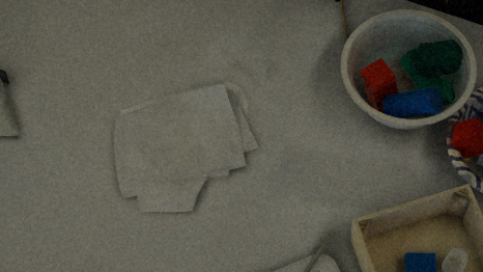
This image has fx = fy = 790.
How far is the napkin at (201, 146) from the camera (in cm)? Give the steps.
Real span ~ 16.1 cm
Opposite edges: (116, 169), (251, 134)
Apparent span = sqrt((251 - 116)**2 + (169 - 134)**2) = 139 px
Distance from the camera = focal length * real span / apparent span = 790 * 16.1 / 139 = 91.5 cm
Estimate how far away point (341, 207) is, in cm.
89.2
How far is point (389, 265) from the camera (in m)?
0.859
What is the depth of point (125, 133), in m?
0.925
